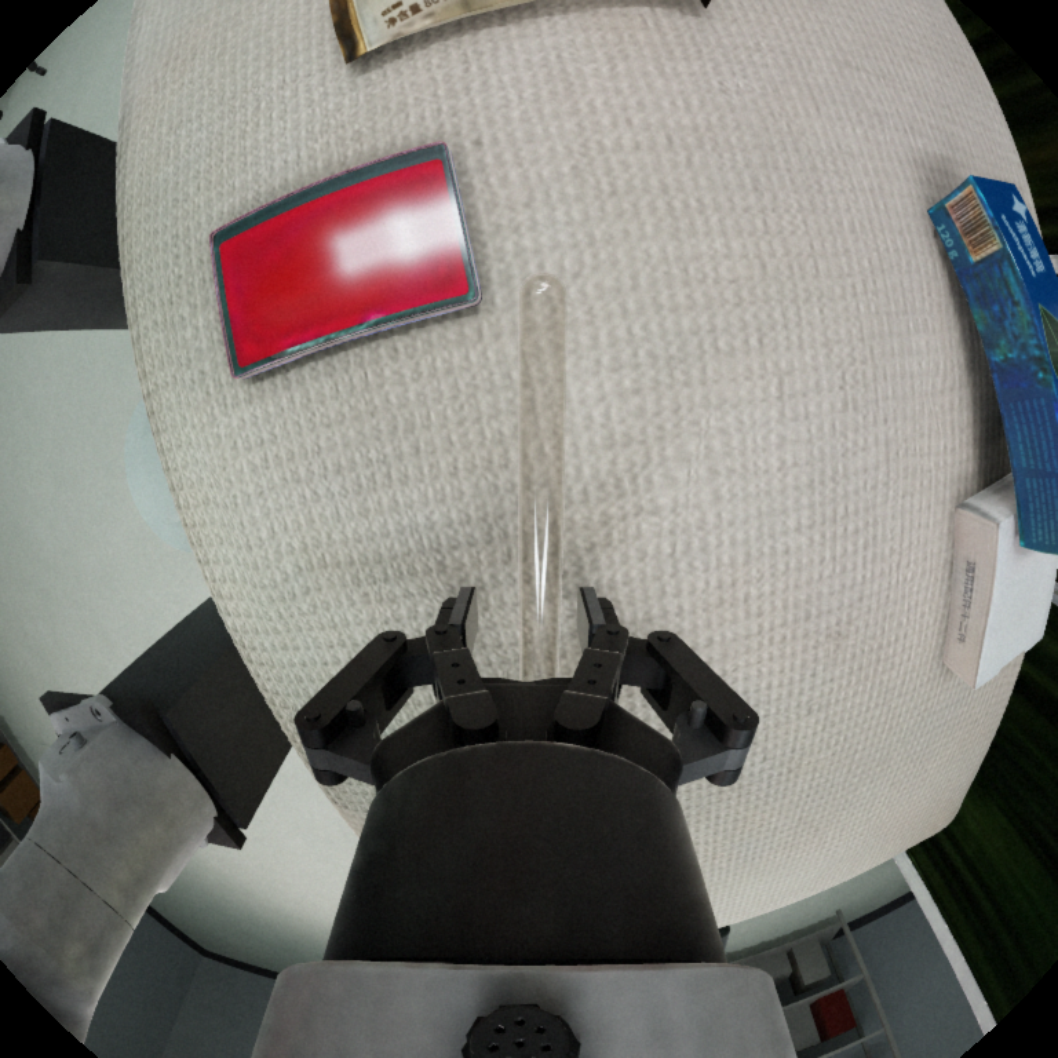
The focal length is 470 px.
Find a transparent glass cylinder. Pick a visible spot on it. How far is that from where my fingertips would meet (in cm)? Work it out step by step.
Where the fingertips would meet: at (527, 610), depth ~ 20.9 cm
Transparent glass cylinder: at (540, 515), depth ~ 19.4 cm
Ahead = object depth - fingertip depth = 19.4 - 20.9 = -1.5 cm
Right of the fingertips ~ 0.6 cm
Down from the fingertips ~ -4.2 cm
Straight-line distance = sqrt(ahead**2 + right**2 + down**2) = sqrt((-1.5)**2 + 0.6**2 + (-4.2)**2) = 4.5 cm
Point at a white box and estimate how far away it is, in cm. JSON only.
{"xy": [988, 595], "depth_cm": 19.0}
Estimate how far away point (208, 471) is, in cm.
21.0
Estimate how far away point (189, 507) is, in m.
0.217
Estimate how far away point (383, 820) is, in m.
0.072
